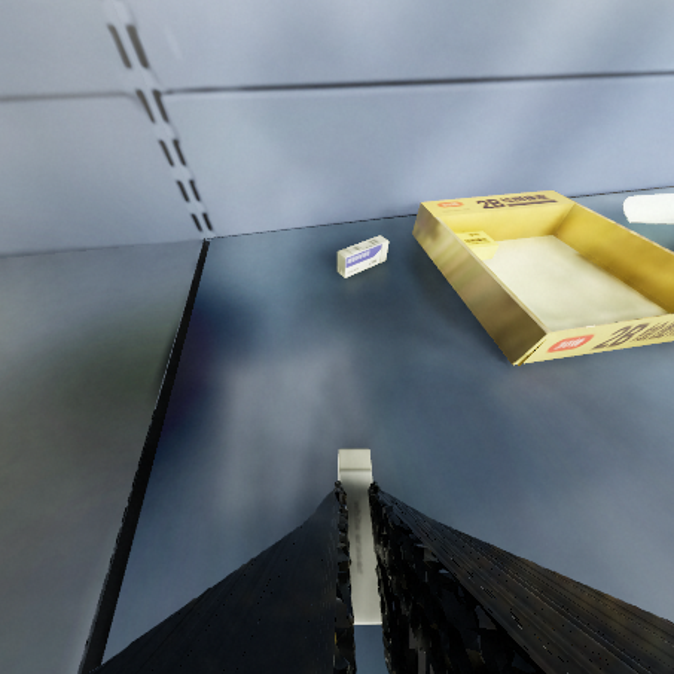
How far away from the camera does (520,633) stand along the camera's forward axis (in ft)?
0.064

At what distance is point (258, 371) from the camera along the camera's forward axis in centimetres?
13.5

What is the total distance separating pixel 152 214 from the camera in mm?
218

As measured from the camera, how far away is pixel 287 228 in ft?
0.824

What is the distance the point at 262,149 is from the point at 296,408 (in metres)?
0.204

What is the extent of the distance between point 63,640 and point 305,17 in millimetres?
309

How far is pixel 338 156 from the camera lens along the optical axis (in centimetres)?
21.9

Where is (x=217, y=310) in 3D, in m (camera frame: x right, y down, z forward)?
(-0.082, -0.016, 0.168)

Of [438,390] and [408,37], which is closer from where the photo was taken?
[438,390]

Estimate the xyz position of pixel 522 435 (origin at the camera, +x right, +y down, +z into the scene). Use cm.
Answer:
(8.4, 4.6, 11.2)

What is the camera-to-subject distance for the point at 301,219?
0.248 m

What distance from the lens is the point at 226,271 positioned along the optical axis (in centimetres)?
19.9

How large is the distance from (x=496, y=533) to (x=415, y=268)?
17.0 centimetres

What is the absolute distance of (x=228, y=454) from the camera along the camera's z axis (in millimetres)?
105

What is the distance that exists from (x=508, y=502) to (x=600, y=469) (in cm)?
4.5

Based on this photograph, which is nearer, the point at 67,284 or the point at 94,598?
the point at 94,598

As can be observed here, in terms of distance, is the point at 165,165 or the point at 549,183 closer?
the point at 165,165
